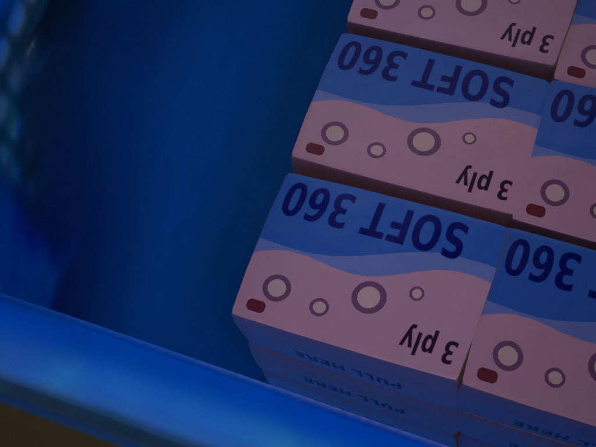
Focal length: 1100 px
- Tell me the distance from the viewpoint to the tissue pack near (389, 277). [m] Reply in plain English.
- From where the picture was taken, the tissue pack near (389, 277) is about 0.572m away.
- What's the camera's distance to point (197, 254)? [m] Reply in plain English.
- The distance from the camera to point (197, 254) is 0.600m.
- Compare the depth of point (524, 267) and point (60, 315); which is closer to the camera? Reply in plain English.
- For point (524, 267) versus point (60, 315), closer to the camera is point (60, 315).
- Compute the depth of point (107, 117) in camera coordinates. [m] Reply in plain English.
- From the lens, point (107, 117) is about 0.475m away.
